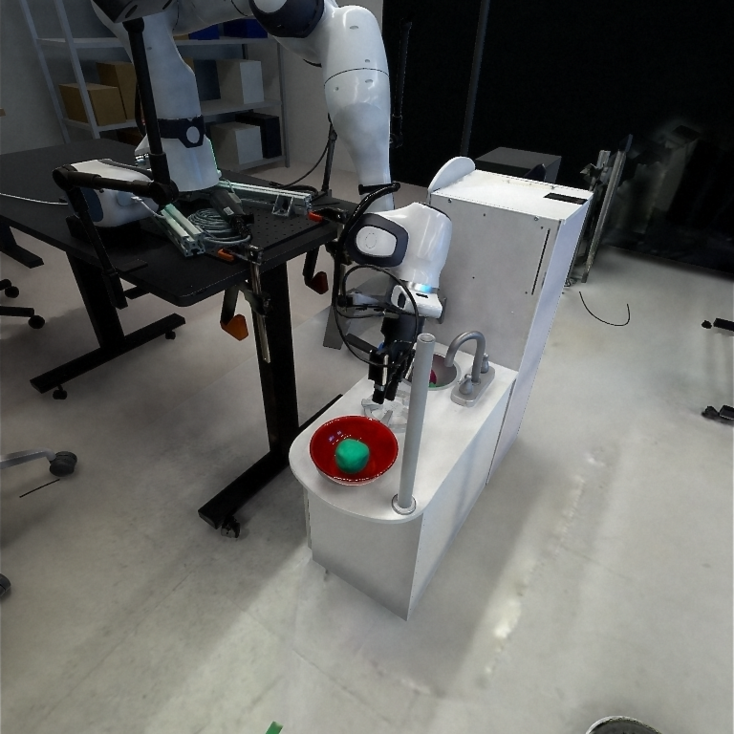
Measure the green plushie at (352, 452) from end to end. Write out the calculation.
Real span ≈ 6.2 cm
Edges: (343, 472), (359, 440)
Apparent span = √((359 − 343)² + (472 − 440)²) = 36 px
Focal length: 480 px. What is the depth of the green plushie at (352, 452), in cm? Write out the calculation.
Depth = focal length × real span / apparent span = 480 × 6.2 / 36 = 82.7 cm
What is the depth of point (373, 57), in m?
0.756
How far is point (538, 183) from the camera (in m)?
1.176
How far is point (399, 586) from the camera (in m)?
1.053
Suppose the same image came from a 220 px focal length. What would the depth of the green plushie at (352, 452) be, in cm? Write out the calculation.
Depth = focal length × real span / apparent span = 220 × 6.2 / 36 = 37.9 cm
